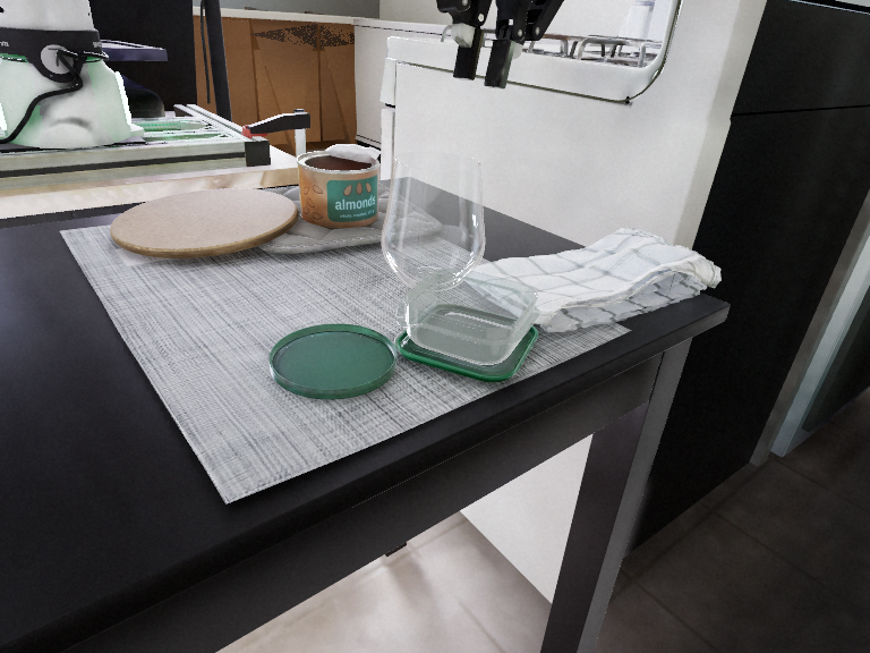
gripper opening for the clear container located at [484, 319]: 8.9 centimetres
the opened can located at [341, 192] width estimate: 8.1 centimetres
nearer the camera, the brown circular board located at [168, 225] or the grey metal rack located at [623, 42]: the brown circular board
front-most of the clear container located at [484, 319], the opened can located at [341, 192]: the clear container
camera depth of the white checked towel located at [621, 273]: 50.8 centimetres
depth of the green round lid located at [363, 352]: 39.4 centimetres
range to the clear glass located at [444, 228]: 44.3 centimetres
